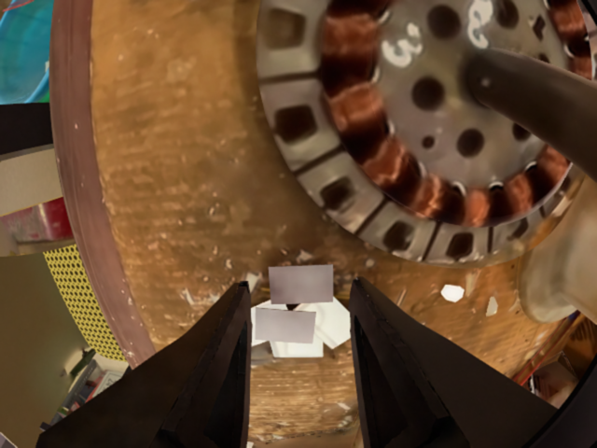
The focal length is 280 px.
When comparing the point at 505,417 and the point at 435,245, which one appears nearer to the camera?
the point at 505,417

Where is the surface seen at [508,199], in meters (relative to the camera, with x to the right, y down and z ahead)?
(0.069, -0.008, 0.073)

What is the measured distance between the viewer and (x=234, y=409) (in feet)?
0.233

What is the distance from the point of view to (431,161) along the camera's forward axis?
7.4 centimetres

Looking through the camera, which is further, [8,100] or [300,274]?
[8,100]

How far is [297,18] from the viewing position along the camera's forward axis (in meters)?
0.054

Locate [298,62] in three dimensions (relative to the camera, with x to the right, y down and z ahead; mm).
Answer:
(0, -40, 61)

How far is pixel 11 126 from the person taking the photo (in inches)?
6.77

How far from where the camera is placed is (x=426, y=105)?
0.212 feet

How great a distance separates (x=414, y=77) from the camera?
2.37 inches

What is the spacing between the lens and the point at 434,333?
5.4 cm

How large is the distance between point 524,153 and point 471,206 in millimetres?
28

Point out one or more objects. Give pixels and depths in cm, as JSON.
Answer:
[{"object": "white scrap", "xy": [453, 291], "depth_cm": 11.3}]

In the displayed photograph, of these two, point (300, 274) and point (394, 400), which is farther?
point (300, 274)

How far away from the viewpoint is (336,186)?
0.081 meters

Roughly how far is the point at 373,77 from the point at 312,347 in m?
0.113

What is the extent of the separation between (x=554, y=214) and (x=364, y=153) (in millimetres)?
88

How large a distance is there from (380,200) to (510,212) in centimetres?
4.6
